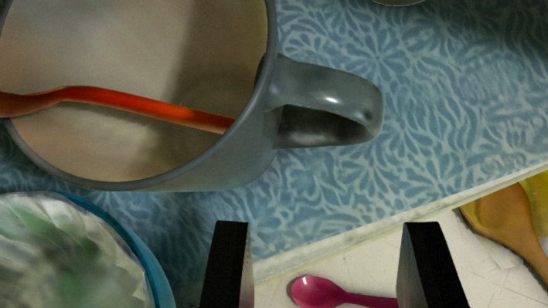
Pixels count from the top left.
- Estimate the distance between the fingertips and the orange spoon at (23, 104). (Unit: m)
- 0.10m
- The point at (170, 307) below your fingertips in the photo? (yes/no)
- yes
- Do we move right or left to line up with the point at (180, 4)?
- left
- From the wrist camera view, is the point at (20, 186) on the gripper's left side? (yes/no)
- yes
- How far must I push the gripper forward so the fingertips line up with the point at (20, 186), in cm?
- 15cm
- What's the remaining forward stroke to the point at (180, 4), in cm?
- 14cm
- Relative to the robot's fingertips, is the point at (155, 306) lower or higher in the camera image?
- lower
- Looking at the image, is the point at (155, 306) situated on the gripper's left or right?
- left
